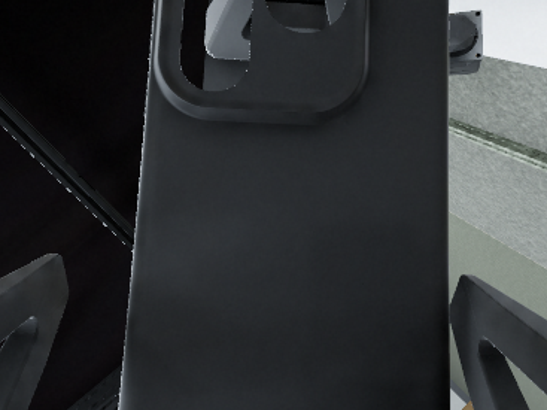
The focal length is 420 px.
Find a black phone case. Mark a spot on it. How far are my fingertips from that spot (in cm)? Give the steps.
Where the fingertips would meet: pixel (261, 283), depth ≈ 10.8 cm
Black phone case: pixel (252, 303), depth ≈ 9.8 cm
Ahead = object depth - fingertip depth = 9.8 - 10.8 = -1.0 cm
Right of the fingertips ≈ -0.2 cm
Down from the fingertips ≈ 0.2 cm
Distance = √(ahead² + right² + down²) = √((-1.0)² + (-0.2)² + 0.2²) = 1.0 cm
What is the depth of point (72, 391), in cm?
138.1
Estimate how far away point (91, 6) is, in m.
1.076
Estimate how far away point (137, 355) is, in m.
0.097
